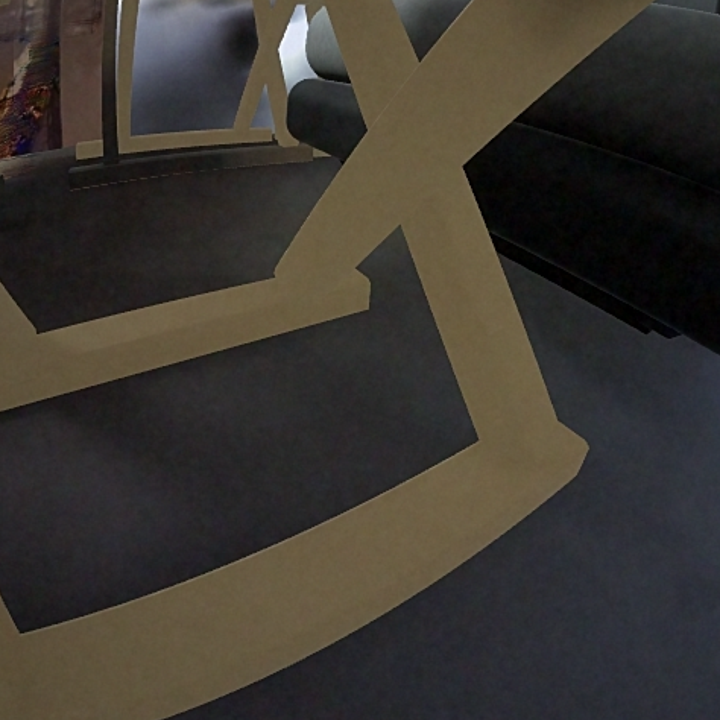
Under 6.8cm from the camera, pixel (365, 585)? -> nope
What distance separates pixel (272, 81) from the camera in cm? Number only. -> 51.2
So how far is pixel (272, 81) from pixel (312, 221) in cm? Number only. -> 44.8
